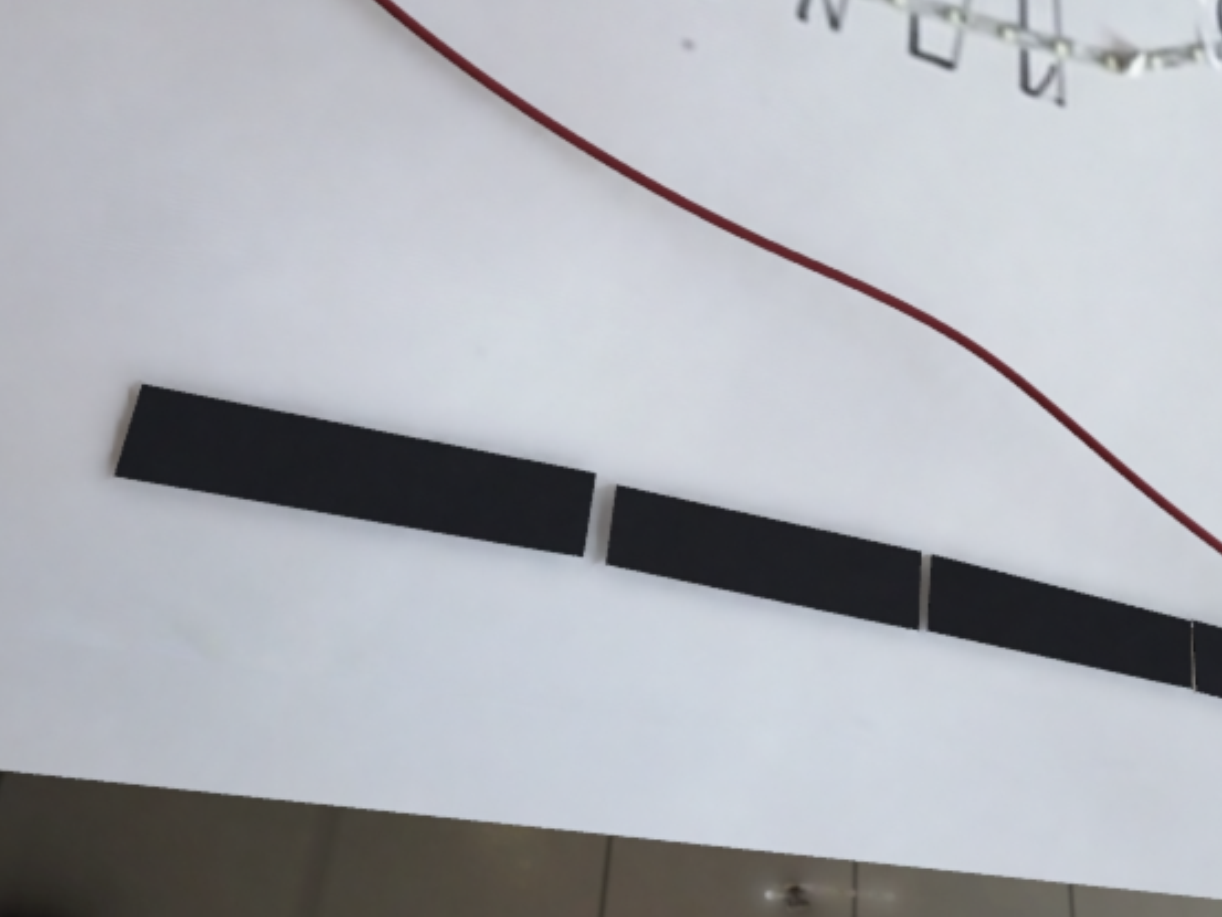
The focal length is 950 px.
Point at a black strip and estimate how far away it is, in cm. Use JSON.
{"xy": [403, 482], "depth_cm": 19.8}
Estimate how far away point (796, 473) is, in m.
0.225
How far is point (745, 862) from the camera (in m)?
1.077
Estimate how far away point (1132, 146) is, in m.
0.273
